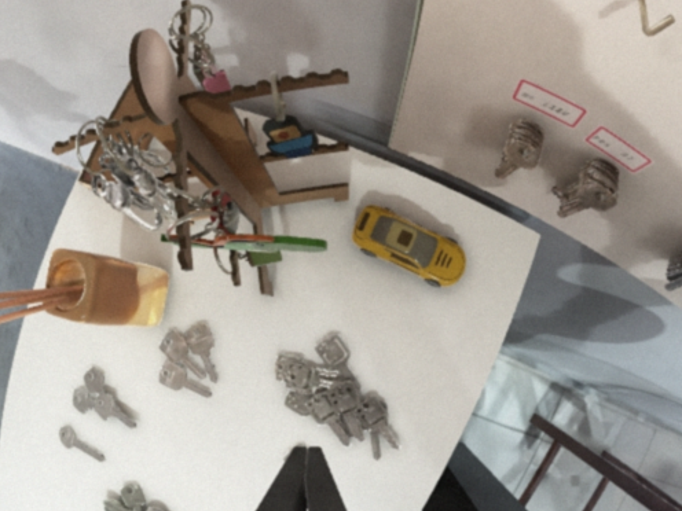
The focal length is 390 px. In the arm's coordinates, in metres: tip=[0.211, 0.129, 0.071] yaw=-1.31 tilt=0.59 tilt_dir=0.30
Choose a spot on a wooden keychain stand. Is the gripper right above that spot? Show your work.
Wooden keychain stand: pixel (197, 142)
Where the gripper would land: (330, 379)
Error right in the picture ≈ -0.049 m
Error up in the picture ≈ 0.118 m
Picture right, in the arm's axes = (cos(yaw), sin(yaw)) = (cos(-1.31), sin(-1.31)) = (0.258, -0.966)
Picture up, in the arm's axes = (-sin(yaw), cos(yaw)) = (0.966, 0.258)
Move = error right * picture right + error up * picture up = -0.049 * (0.258, -0.966) + 0.118 * (0.966, 0.258) = (0.101, 0.078) m
Target = tip + move = (0.211, 0.129) + (0.101, 0.078) = (0.312, 0.207) m
Distance to move = sqrt(0.101^2 + 0.078^2) = 0.128 m
Lined up (within 0.02 m)? 0.128 >= 0.02, so no
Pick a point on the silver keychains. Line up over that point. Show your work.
Silver keychains: pixel (128, 166)
Where the gripper would land: (330, 379)
Error right in the picture ≈ -0.084 m
Error up in the picture ≈ 0.111 m
Picture right, in the arm's axes = (cos(yaw), sin(yaw)) = (cos(-1.31), sin(-1.31)) = (0.258, -0.966)
Picture up, in the arm's axes = (-sin(yaw), cos(yaw)) = (0.966, 0.258)
Move = error right * picture right + error up * picture up = -0.084 * (0.258, -0.966) + 0.111 * (0.966, 0.258) = (0.086, 0.110) m
Target = tip + move = (0.211, 0.129) + (0.086, 0.110) = (0.297, 0.239) m
Distance to move = sqrt(0.086^2 + 0.110^2) = 0.140 m
Already lined up (within 0.02 m)? 0.140 >= 0.02, so no
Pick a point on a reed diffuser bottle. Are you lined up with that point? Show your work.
Reed diffuser bottle: pixel (113, 285)
Where the gripper would land: (330, 379)
Error right in the picture ≈ -0.129 m
Error up in the picture ≈ 0.064 m
Picture right, in the arm's axes = (cos(yaw), sin(yaw)) = (cos(-1.31), sin(-1.31)) = (0.258, -0.966)
Picture up, in the arm's axes = (-sin(yaw), cos(yaw)) = (0.966, 0.258)
Move = error right * picture right + error up * picture up = -0.129 * (0.258, -0.966) + 0.064 * (0.966, 0.258) = (0.029, 0.141) m
Target = tip + move = (0.211, 0.129) + (0.029, 0.141) = (0.240, 0.270) m
Distance to move = sqrt(0.029^2 + 0.141^2) = 0.144 m
Lined up (within 0.02 m)? 0.144 >= 0.02, so no
